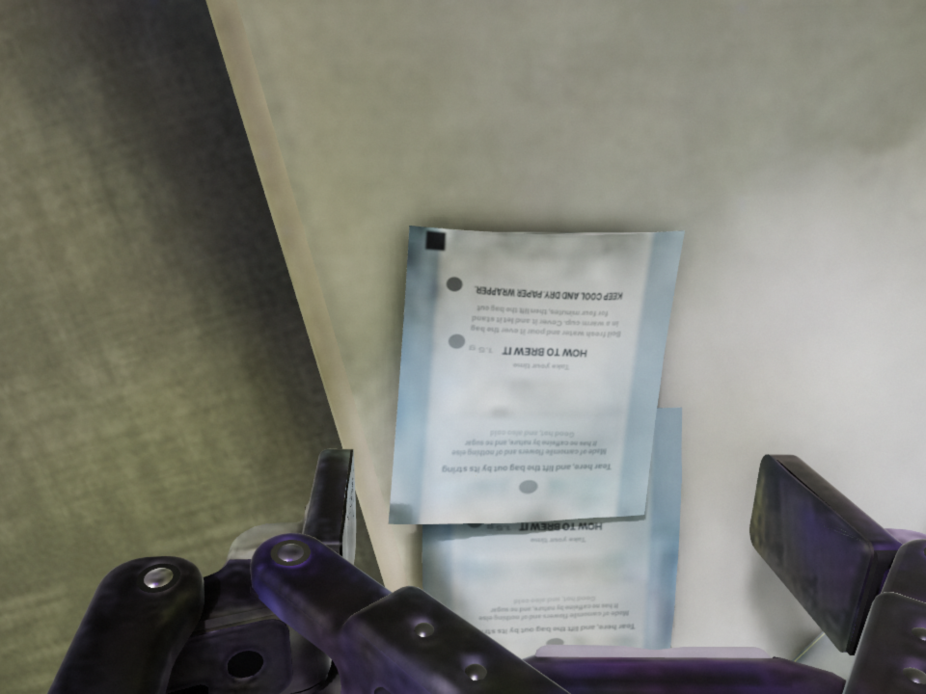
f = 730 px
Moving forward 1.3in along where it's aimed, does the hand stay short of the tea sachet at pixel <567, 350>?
no
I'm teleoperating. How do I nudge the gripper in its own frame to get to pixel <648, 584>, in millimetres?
right 35; down 44; forward 17
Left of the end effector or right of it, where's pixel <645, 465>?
right
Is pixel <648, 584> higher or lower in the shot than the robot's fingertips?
lower
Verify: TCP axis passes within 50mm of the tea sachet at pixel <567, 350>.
yes
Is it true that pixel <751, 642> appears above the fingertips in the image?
no
